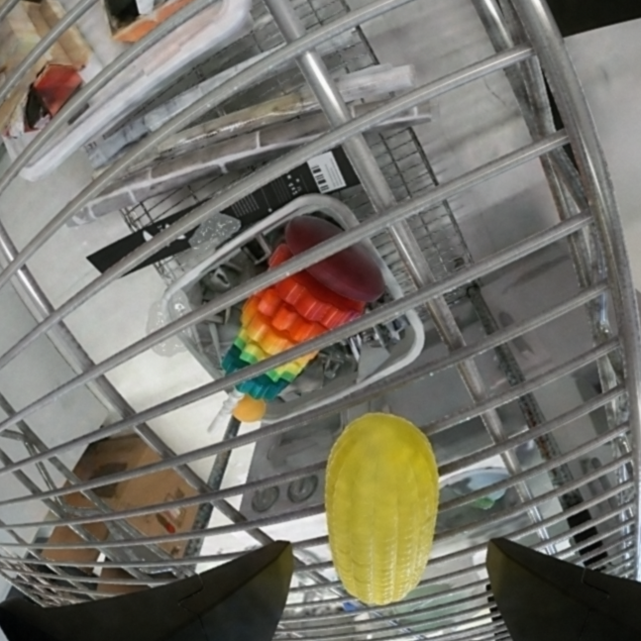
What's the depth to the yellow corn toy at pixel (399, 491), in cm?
It's roughly 9 cm from the lens.
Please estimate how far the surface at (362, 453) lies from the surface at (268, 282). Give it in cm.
About 4 cm apart.
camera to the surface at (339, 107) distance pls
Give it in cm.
The surface at (339, 107) sits about 8 cm away.
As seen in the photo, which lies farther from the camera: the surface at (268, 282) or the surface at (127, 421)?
It would be the surface at (127, 421).
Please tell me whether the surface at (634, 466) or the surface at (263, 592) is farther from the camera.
The surface at (634, 466) is further.
